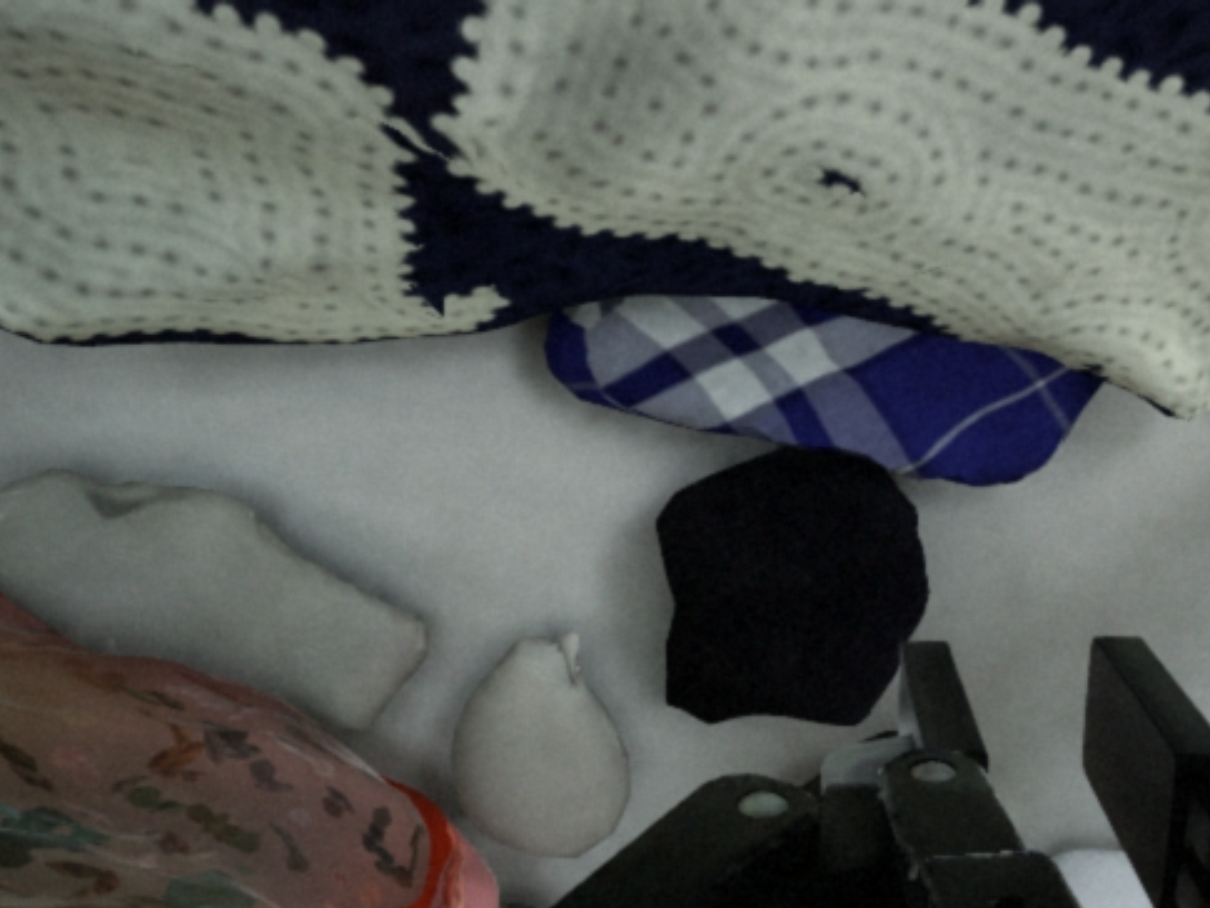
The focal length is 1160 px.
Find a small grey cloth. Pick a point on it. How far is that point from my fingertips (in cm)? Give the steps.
Where the fingertips would meet: pixel (1018, 700), depth ≈ 16.9 cm
Small grey cloth: pixel (68, 567), depth ≈ 25.8 cm
Forward = object depth − fingertip depth = 25.8 − 16.9 = 8.9 cm
Right of the fingertips ≈ -19.2 cm
Down from the fingertips ≈ -2.2 cm
Total distance = √(forward² + right² + down²) = √(8.9² + (-19.2)² + (-2.2)²) = 21.3 cm
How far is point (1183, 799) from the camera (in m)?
0.13
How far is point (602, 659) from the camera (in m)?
0.32
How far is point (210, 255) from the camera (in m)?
0.19
